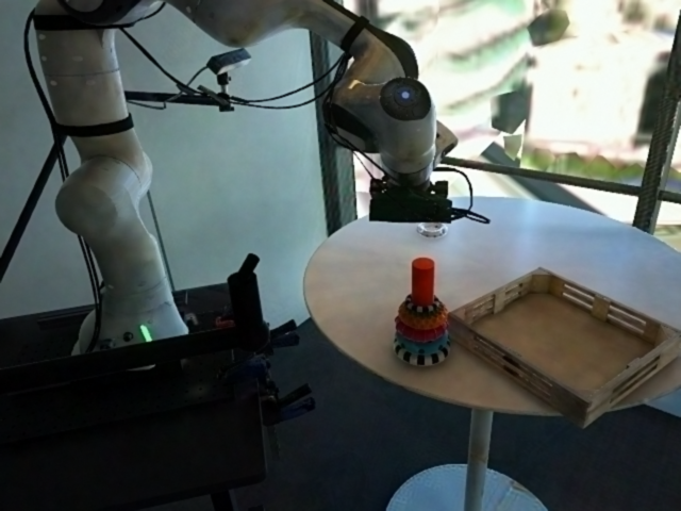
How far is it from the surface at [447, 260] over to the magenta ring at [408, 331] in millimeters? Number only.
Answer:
407
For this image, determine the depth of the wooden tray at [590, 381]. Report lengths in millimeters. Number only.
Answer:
882
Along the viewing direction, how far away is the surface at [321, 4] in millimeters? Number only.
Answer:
763
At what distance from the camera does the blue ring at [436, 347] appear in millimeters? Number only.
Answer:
927
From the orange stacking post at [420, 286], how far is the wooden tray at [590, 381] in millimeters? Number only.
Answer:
329
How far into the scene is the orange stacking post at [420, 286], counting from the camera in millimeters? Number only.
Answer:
895
